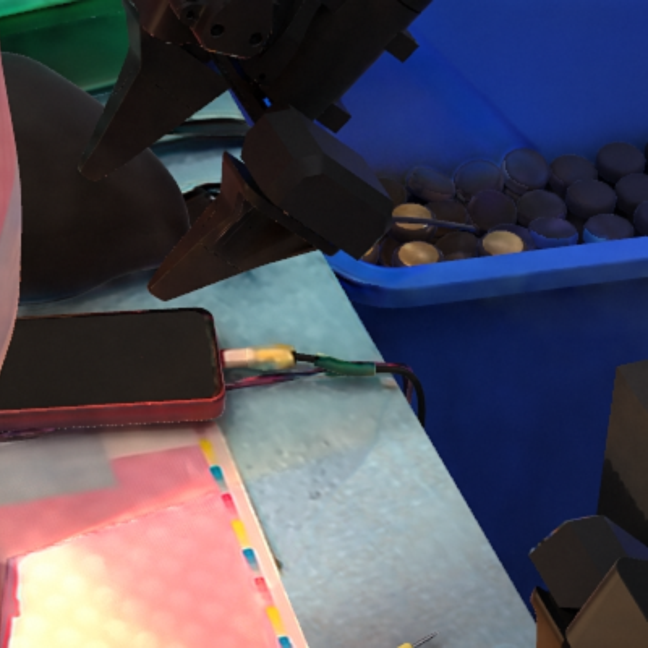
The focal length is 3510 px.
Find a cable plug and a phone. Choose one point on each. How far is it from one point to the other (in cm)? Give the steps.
Cable plug: at (251, 357), depth ≈ 176.4 cm
Phone: at (54, 352), depth ≈ 176.5 cm
Offset across the image ≈ 9.9 cm
Depth offset = 176.5 − 176.4 = 0.1 cm
Distance = √(offset across the image² + depth offset²) = √(9.9² + 0.1²) = 9.9 cm
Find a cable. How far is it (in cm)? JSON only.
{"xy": [324, 363], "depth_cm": 176.7}
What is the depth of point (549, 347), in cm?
191.9
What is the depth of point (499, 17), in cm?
231.1
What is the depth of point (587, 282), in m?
1.867
